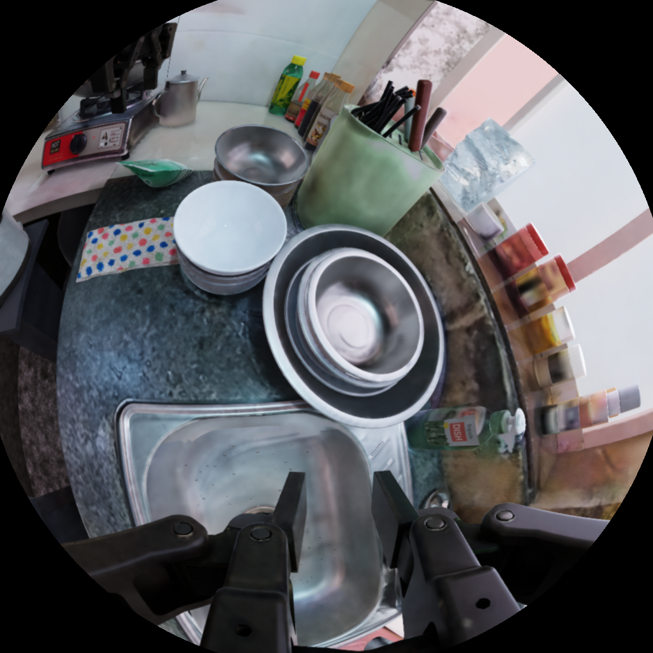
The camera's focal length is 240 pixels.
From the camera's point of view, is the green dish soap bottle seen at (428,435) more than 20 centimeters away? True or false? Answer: true
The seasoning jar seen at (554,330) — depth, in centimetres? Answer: 26.6
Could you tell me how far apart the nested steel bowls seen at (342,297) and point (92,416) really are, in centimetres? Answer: 39.7
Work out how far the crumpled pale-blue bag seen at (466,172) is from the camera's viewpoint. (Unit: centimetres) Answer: 34.2
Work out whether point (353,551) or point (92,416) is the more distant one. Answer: point (353,551)
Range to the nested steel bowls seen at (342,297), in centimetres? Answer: 35.1
